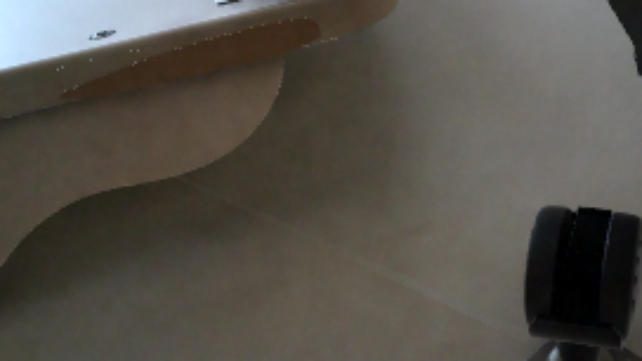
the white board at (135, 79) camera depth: 39 cm
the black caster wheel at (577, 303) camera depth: 33 cm
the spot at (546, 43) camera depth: 51 cm
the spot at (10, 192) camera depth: 41 cm
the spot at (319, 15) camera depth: 39 cm
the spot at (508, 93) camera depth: 48 cm
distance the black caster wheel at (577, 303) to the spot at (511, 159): 13 cm
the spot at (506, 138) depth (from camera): 46 cm
